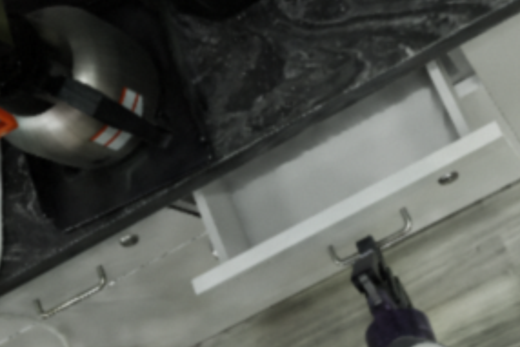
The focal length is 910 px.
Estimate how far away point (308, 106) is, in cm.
99.5
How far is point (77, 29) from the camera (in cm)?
94.1
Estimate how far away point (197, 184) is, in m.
1.046
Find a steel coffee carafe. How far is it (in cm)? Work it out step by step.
Pixel: (102, 79)
Opposite edges: (64, 163), (104, 21)
Apparent size = √((104 − 64)² + (163 − 21)²) = 148 px
True size ≈ 15.8 cm
Depth = focal length × true size ÷ apparent size = 910 × 15.8 ÷ 148 = 97.1 cm
